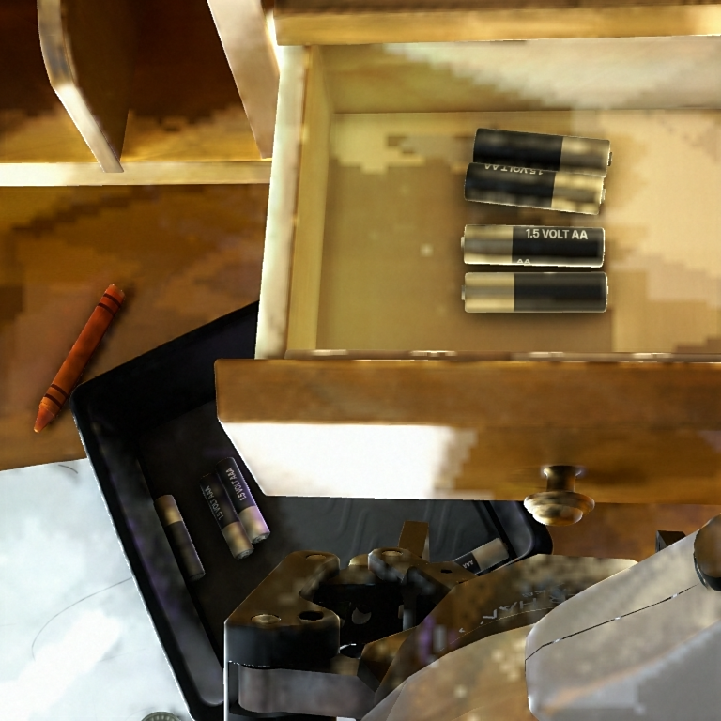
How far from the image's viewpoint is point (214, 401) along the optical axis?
0.604 metres

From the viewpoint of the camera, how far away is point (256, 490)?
1.915 ft

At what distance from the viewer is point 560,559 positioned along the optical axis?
215 mm

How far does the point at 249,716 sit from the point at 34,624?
1.163ft

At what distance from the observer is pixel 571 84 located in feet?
1.433

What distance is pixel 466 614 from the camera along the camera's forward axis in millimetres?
201

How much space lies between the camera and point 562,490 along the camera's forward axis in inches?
14.64

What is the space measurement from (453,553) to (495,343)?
0.567 feet

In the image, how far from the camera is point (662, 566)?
0.155 meters

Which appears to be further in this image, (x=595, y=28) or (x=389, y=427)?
(x=595, y=28)

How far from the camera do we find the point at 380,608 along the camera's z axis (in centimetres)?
29.7

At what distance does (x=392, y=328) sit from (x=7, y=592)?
269mm

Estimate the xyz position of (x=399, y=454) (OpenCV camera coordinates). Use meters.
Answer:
(0.012, 0.029, 0.373)

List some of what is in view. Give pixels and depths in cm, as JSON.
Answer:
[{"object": "thin battery", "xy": [186, 547], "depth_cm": 56.6}, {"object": "thick battery", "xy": [500, 284], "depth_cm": 41.6}, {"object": "red thin stick", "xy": [69, 374], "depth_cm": 62.0}]

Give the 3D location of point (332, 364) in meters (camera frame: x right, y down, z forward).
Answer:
(-0.008, 0.001, 0.355)

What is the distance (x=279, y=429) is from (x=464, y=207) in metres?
0.130

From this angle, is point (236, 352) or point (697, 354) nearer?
point (697, 354)

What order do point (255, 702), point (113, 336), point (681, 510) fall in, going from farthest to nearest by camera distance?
1. point (113, 336)
2. point (681, 510)
3. point (255, 702)
